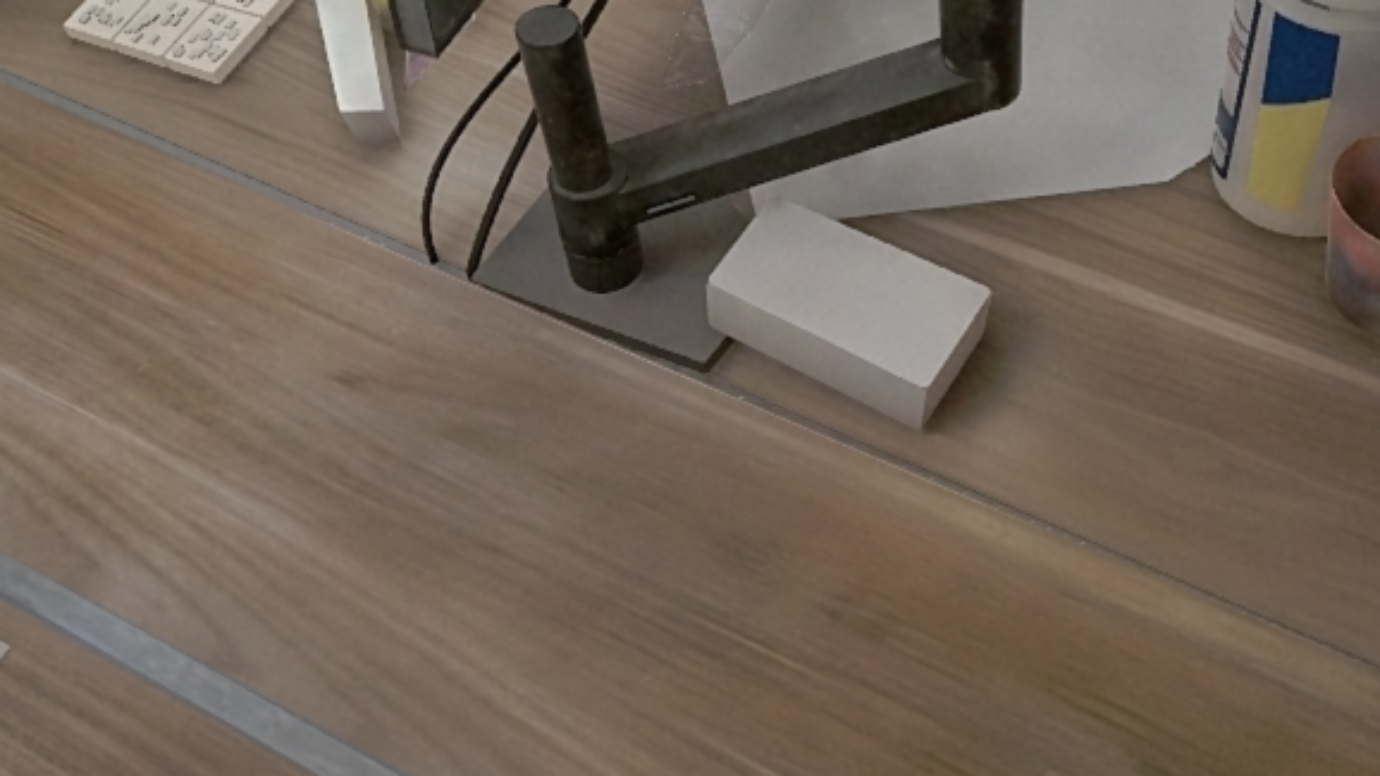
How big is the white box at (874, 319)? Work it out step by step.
Physical size ≈ 14.9 cm
Edges: (731, 248), (964, 364)
Size in pixels = sqrt((964 - 731)^2 + (364 - 248)^2) = 260 px
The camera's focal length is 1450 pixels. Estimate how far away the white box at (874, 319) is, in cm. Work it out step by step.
Distance from the camera = focal length * physical size / size in pixels = 1450 * 14.9 / 260 = 83.1 cm
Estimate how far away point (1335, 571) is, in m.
0.747
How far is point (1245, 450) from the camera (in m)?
0.796
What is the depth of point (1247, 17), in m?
0.793
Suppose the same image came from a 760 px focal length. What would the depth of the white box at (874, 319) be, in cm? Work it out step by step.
Distance from the camera = focal length * physical size / size in pixels = 760 * 14.9 / 260 = 43.6 cm
